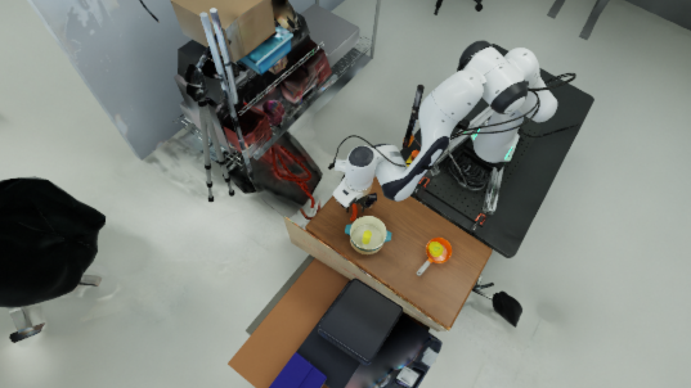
The estimated depth of the cardboard panel at (305, 240) from the camera is 1.4 m.
Of the black box at (366, 326) and the blue plastic tray at (268, 54), the one in front from the camera's view is the black box.
The white pot at (377, 244) has a depth from the camera of 1.4 m.
